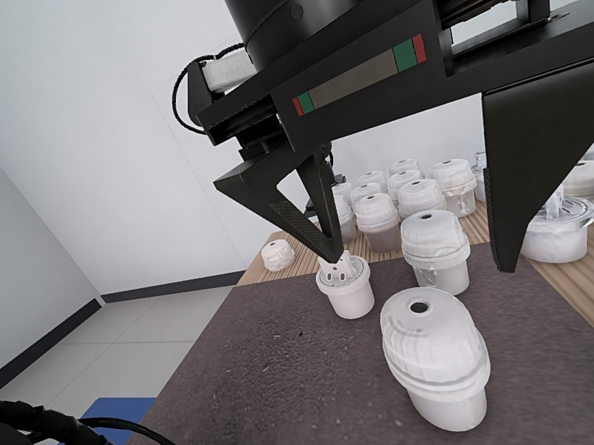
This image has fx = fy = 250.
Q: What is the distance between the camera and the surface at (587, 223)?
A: 18.3 cm
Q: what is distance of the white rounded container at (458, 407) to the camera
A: 12.8 cm
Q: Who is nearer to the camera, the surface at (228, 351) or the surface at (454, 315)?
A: the surface at (454, 315)
